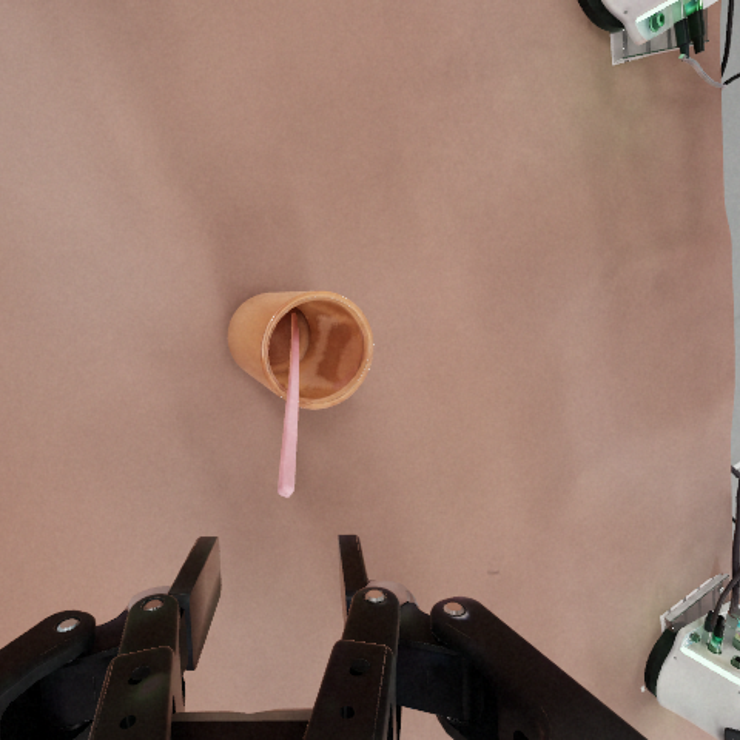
Input: Quick one: lateral offset from the jaws to the surface at (327, 94)? Tell me briefly.
Output: Maybe 0.9 inches right.
Input: Euclidean distance, fingertips → the pink chopstick at pixel (293, 378)? Answer in a sentence.
Output: The pink chopstick at pixel (293, 378) is 5.9 inches away.
Input: In this wrist-cam shot, should you move up or down to point straight at the surface at (327, 94)? Tell me briefly.
Output: Up, in the image.
Input: What advance is still needed to bring the fingertips level with the surface at (327, 94)? Tell me briefly.
Output: Roughly 10.0 inches.
